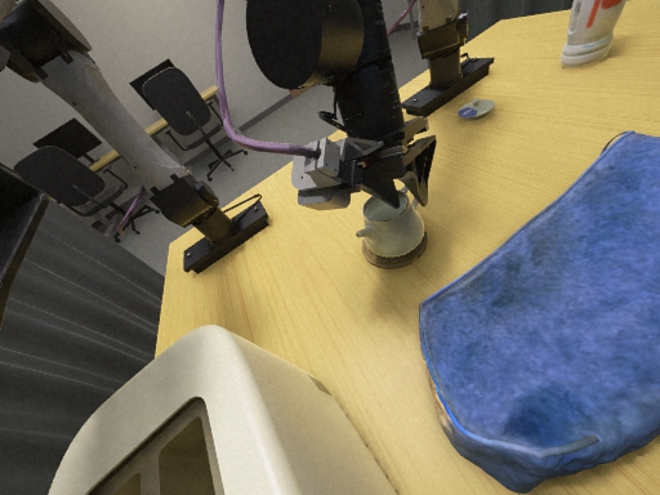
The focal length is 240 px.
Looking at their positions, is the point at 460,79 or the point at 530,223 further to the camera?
the point at 460,79

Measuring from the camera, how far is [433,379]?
22.4cm

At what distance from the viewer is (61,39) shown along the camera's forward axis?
1.022ft

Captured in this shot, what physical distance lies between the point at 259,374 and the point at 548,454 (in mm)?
172

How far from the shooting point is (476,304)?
25.9cm

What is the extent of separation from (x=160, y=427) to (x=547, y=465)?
22.0cm

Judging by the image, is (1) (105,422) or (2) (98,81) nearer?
(1) (105,422)

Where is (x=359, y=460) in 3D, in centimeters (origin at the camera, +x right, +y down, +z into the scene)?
(2.1, 15.4, 17.4)

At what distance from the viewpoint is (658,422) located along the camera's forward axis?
143 mm

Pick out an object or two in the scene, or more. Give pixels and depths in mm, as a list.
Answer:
- round coaster (383, 264): 340 mm
- white teapot lid (485, 108): 460 mm

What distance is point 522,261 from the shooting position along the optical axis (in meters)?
0.262

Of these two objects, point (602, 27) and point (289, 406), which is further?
point (602, 27)

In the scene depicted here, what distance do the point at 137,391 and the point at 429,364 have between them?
23.9 cm

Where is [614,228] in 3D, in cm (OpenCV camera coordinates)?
(27.5, -1.8, 23.3)

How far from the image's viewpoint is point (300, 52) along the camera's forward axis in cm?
14.5

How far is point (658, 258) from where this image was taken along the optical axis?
20.1 cm

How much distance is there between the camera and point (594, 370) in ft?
0.563

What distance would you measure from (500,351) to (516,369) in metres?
0.021
